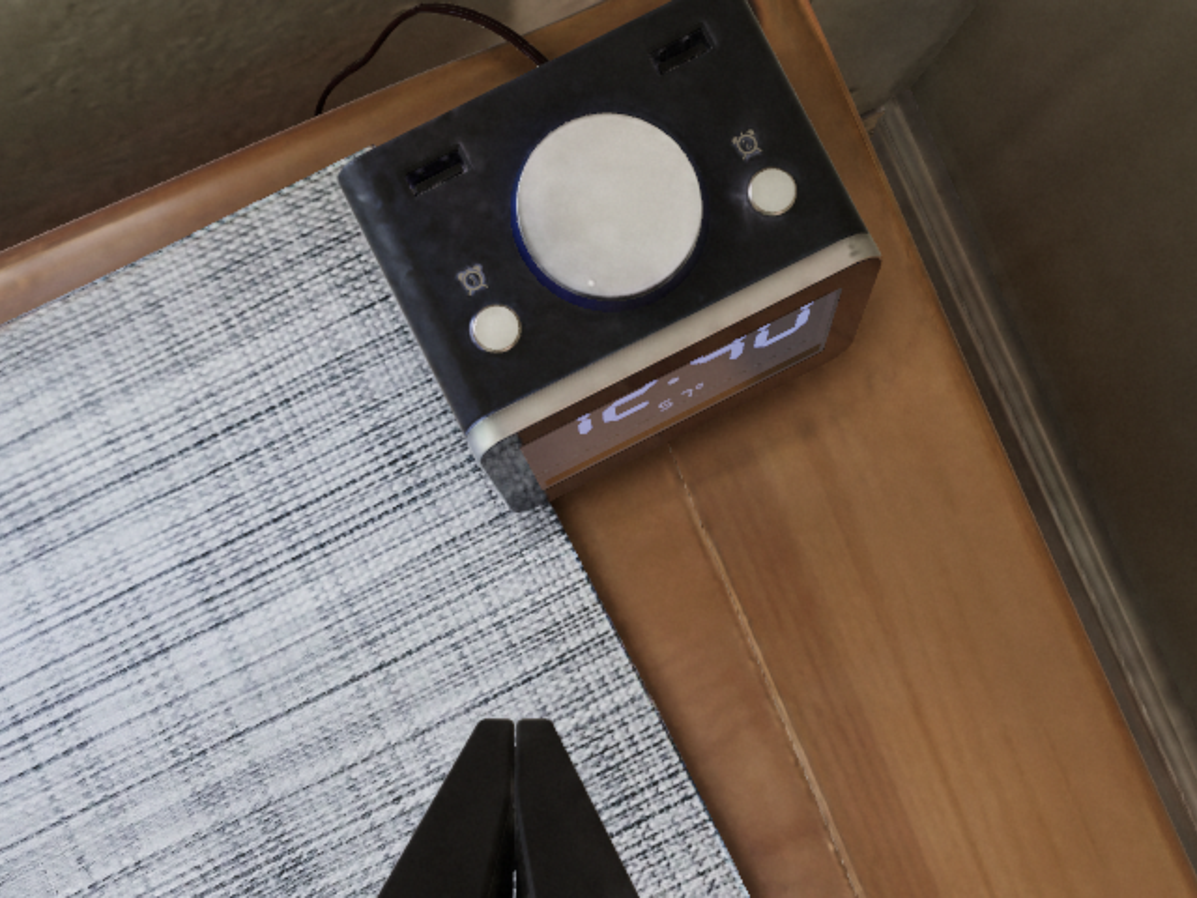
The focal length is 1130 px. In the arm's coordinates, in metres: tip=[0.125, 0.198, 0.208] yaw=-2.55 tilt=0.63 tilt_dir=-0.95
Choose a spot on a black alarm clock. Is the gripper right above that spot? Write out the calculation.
Black alarm clock: pixel (528, 232)
Spot straight below the gripper: (542, 622)
Offset right in the image ~ -0.002 m
Offset up in the image ~ 0.087 m
Image right, in the arm's axes = (cos(yaw), sin(yaw)) = (cos(-2.55), sin(-2.55)) = (-0.830, -0.558)
Image up, in the arm's axes = (-sin(yaw), cos(yaw)) = (0.558, -0.830)
Move = offset right * image right + offset up * image up = -0.002 * (-0.830, -0.558) + 0.087 * (0.558, -0.830) = (0.050, -0.071) m
Goal = tip + move = (0.125, 0.198) + (0.050, -0.071) = (0.175, 0.127) m
Distance to move = sqrt(0.050**2 + (-0.071)**2) = 0.087 m
Lined up (within 0.02 m)? 0.087 >= 0.02, so no
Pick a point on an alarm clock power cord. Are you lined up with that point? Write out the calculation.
Alarm clock power cord: pixel (345, 73)
Spot straight below the gripper: (542, 622)
Offset right in the image ~ -0.063 m
Offset up in the image ~ 0.165 m
Image right, in the arm's axes = (cos(yaw), sin(yaw)) = (cos(-2.55), sin(-2.55)) = (-0.830, -0.558)
Image up, in the arm's axes = (-sin(yaw), cos(yaw)) = (0.558, -0.830)
Move = offset right * image right + offset up * image up = -0.063 * (-0.830, -0.558) + 0.165 * (0.558, -0.830) = (0.144, -0.102) m
Goal = tip + move = (0.125, 0.198) + (0.144, -0.102) = (0.269, 0.096) m
Distance to move = sqrt(0.144**2 + (-0.102)**2) = 0.176 m
Lined up (within 0.02 m)? 0.176 >= 0.02, so no
